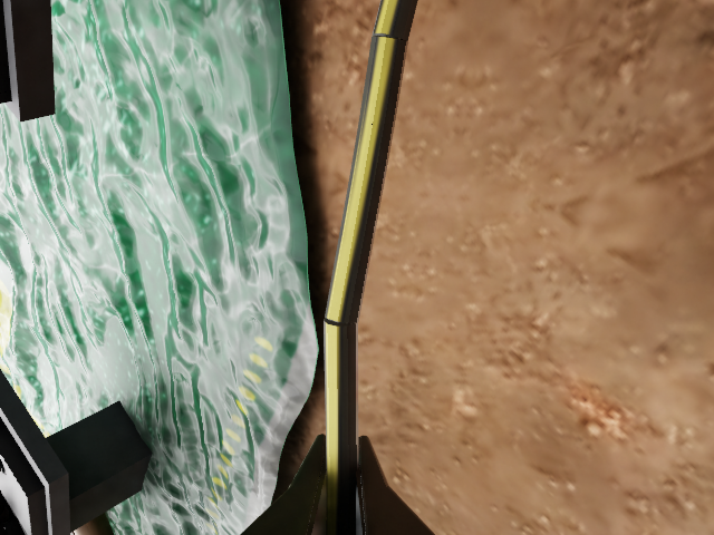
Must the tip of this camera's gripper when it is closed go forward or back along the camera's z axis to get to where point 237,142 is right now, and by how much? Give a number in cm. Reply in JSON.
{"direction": "forward", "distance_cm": 16.5}

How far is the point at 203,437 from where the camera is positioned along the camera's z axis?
0.478 meters

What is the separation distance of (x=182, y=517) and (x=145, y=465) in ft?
0.165

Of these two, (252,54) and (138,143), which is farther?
(138,143)

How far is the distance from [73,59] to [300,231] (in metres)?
0.198

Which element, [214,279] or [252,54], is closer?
[252,54]

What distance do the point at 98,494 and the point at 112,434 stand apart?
43 mm

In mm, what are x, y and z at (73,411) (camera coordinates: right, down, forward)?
(-239, 121, 616)

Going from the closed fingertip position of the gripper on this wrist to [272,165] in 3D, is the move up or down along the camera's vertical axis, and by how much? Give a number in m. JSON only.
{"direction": "up", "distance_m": 0.100}

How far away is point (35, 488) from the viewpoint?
16.81 inches

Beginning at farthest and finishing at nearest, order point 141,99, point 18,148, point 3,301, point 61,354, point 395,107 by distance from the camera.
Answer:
1. point 3,301
2. point 61,354
3. point 18,148
4. point 141,99
5. point 395,107

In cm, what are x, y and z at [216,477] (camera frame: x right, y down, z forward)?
(-9.1, 13.7, 47.8)

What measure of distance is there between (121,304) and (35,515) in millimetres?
142

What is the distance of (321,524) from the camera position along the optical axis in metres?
0.150

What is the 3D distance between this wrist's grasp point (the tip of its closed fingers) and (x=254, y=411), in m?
0.244

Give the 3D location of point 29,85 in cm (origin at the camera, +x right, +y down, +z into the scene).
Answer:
(-10.5, -5.8, 23.5)

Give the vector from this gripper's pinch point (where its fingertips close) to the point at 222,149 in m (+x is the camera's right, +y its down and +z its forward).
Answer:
(-0.062, -0.111, 0.177)

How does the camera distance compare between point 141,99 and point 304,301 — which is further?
point 141,99

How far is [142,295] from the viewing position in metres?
0.481

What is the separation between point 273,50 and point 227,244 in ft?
0.398

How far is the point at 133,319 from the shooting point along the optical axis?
1.652 feet

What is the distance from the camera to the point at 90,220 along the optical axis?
0.486m

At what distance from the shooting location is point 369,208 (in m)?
0.142

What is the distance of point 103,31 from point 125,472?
31.0 cm

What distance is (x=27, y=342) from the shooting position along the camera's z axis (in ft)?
2.073

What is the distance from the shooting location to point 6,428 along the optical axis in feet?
1.467

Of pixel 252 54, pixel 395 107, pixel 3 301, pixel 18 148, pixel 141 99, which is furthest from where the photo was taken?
pixel 3 301
